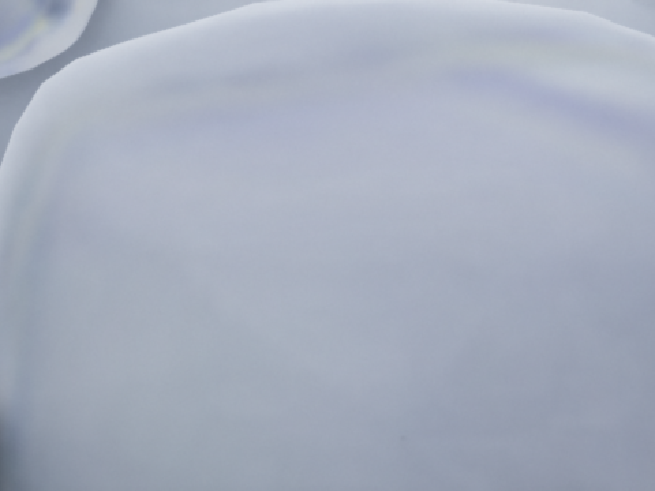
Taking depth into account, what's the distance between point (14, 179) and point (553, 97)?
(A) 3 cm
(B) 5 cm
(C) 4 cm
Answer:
(B) 5 cm
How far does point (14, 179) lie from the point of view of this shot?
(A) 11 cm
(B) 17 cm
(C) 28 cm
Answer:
(A) 11 cm
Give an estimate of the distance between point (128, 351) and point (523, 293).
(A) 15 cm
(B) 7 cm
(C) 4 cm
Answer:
(C) 4 cm
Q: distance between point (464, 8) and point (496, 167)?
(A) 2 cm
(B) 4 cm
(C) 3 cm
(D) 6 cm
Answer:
(A) 2 cm
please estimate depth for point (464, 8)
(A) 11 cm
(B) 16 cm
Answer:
(A) 11 cm
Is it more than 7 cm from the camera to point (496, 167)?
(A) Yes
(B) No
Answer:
(A) Yes
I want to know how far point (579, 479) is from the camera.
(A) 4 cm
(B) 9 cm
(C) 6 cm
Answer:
(B) 9 cm
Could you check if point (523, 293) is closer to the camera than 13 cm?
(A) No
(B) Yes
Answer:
(B) Yes
